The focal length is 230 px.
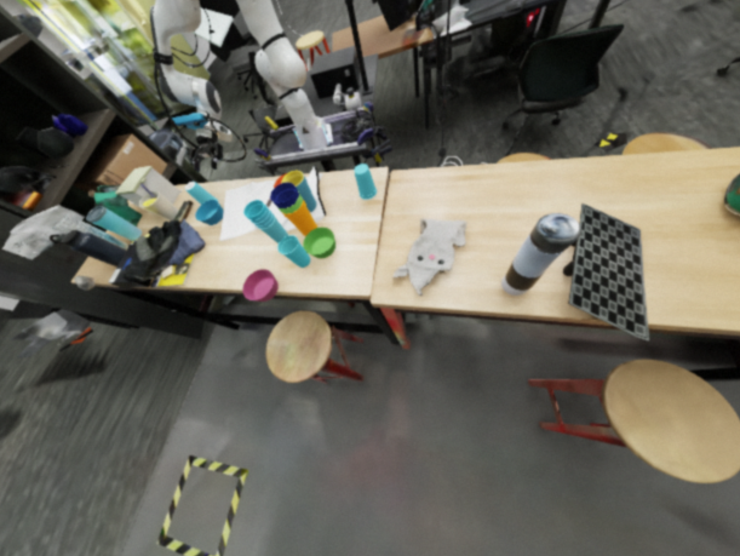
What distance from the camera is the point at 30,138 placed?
1374mm

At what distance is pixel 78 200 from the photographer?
5.553 feet

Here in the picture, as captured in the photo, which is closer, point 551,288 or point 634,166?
point 551,288

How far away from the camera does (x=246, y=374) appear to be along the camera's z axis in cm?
182.3

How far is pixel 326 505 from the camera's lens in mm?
1345

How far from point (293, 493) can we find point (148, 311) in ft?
5.130

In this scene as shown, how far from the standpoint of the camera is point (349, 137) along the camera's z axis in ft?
3.801

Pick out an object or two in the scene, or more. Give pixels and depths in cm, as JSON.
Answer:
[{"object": "black chequered board", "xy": [615, 268], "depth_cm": 60.0}, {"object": "grey knitted animal", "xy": [425, 253], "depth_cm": 75.6}, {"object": "whitish container", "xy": [153, 179], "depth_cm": 113.5}, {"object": "dark gloves", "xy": [147, 258], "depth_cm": 95.4}, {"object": "blue cloth", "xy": [195, 241], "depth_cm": 100.0}]

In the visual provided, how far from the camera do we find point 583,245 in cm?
61.3

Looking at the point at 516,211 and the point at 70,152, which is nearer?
the point at 516,211

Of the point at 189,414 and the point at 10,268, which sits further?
the point at 189,414

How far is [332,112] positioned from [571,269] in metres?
1.414

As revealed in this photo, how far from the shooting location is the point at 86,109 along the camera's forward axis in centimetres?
155.9

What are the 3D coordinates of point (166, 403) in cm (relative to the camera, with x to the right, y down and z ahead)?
(-163.2, 101.3, 188.0)

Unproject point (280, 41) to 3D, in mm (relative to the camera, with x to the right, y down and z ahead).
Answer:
(-320, -853, 856)

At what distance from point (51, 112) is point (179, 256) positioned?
1.723 metres

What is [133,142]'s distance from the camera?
5.480 feet

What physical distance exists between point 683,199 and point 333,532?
2.105 metres
